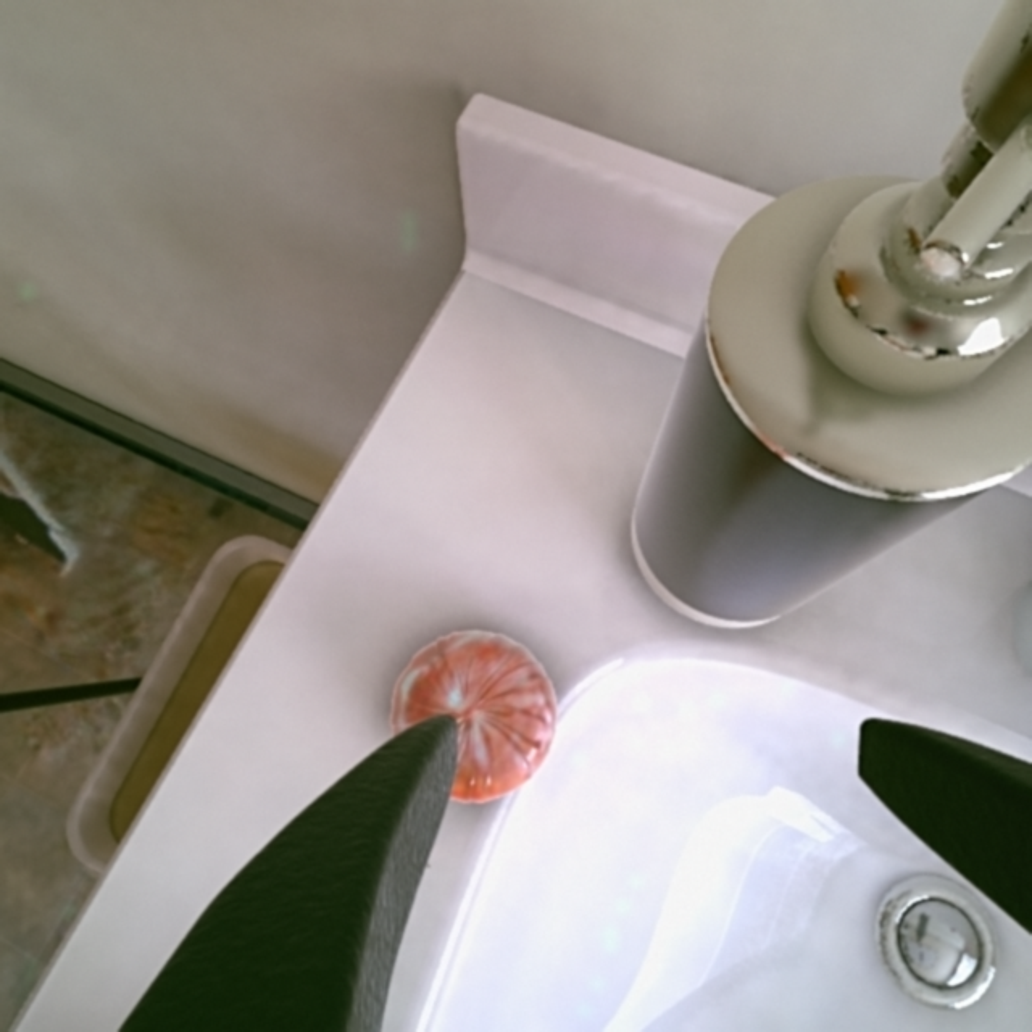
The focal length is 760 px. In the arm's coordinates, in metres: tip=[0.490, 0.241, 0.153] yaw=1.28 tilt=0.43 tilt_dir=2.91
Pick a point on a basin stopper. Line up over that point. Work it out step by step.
Basin stopper: pixel (948, 936)
Spot straight below the gripper: (609, 760)
Gap right in the picture ≈ 0.154 m
Gap up in the picture ≈ -0.074 m
Picture right, in the arm's axes = (cos(yaw), sin(yaw)) = (cos(1.28), sin(1.28)) = (0.287, 0.958)
Picture up, in the arm's axes = (-sin(yaw), cos(yaw)) = (-0.958, 0.287)
Move = gap right · picture right + gap up · picture up = 0.154 · (0.287, 0.958) + (-0.074) · (-0.958, 0.287) = (0.115, 0.126) m
Goal = tip + move = (0.490, 0.241) + (0.115, 0.126) = (0.605, 0.367) m
Length of the move = √(0.115² + 0.126²) = 0.171 m
Lined up already (within 0.02 m)? 0.171 ≥ 0.02, so no
